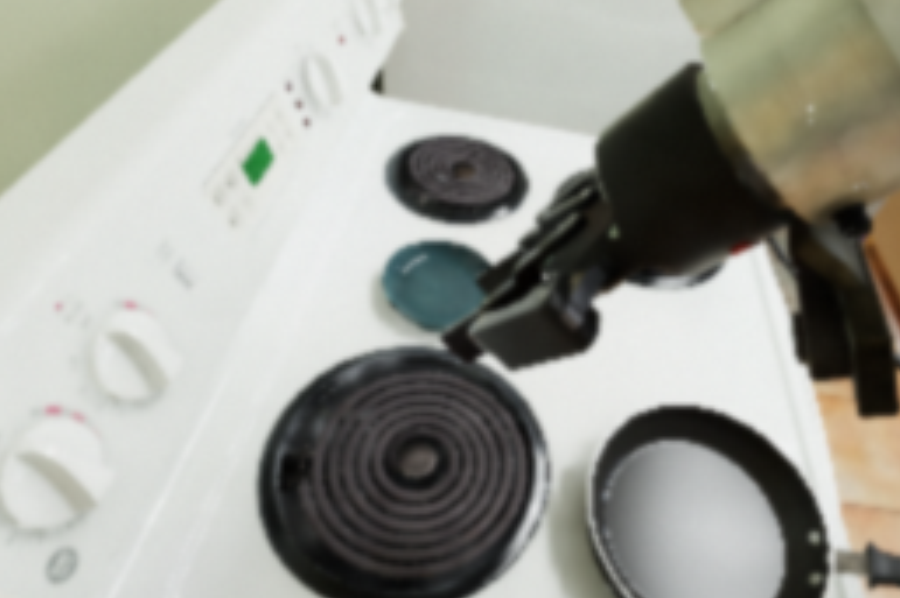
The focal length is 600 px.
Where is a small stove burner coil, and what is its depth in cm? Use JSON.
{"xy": [485, 169], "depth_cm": 81.4}
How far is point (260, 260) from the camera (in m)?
0.478
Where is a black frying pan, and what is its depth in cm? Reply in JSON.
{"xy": [772, 561], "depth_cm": 50.8}
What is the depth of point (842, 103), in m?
0.174
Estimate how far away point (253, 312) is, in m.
0.591
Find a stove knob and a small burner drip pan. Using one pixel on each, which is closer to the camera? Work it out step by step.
Stove knob: at (131, 368), depth ≈ 33.9 cm
Small burner drip pan: at (499, 208), depth ≈ 76.9 cm
Depths: 33.9 < 76.9
Closer: stove knob
